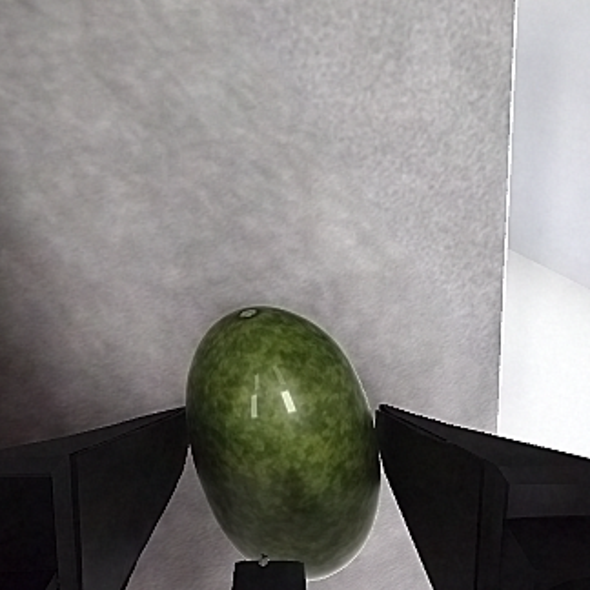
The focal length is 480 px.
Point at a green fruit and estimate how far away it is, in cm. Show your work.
Pixel: (315, 501)
Edge pixels: (249, 306), (317, 579)
Apparent size = √((317 - 249)² + (579 - 306)²) = 281 px
Real size ≈ 7.8 cm
Distance from the camera = focal length × real size / apparent size = 480 × 7.8 / 281 = 13.3 cm
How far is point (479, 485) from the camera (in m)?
0.09
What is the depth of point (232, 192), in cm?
16.8
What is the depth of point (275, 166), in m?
0.17
